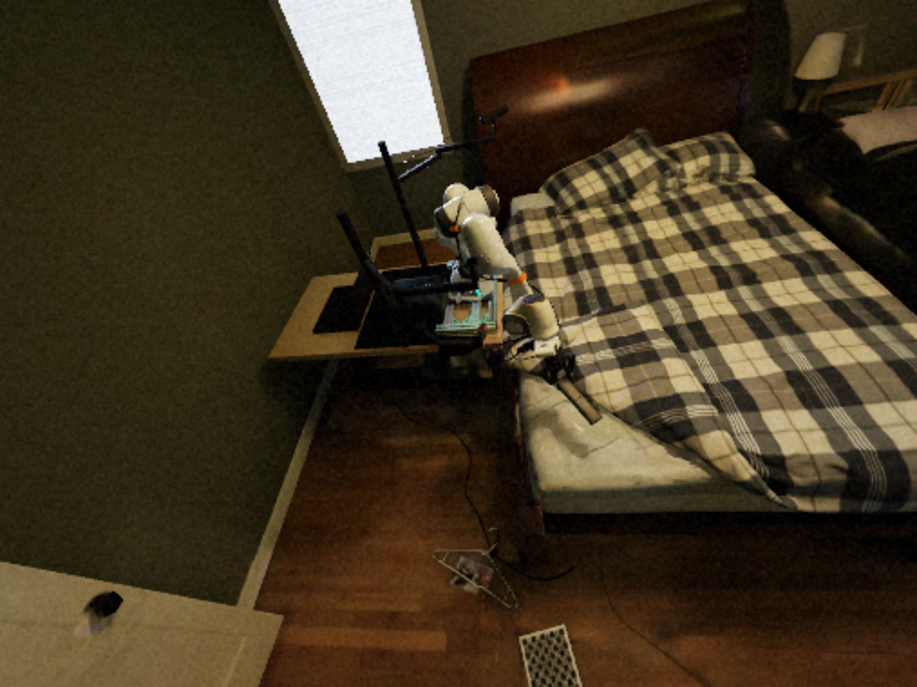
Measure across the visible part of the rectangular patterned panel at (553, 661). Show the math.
Real size ≈ 18.9 cm
Opposite edges: (526, 669), (573, 656)
Apparent size = √((573 - 526)² + (669 - 656)²) = 49 px
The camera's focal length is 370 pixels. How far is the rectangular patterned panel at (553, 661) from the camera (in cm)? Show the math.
Depth = focal length · real size / apparent size = 370 · 18.9 / 49 = 142.7 cm
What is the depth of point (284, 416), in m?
2.097
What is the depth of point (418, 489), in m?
1.952
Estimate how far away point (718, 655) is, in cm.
132.4
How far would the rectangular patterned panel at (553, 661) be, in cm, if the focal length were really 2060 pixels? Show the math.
Depth = focal length · real size / apparent size = 2060 · 18.9 / 49 = 794.6 cm
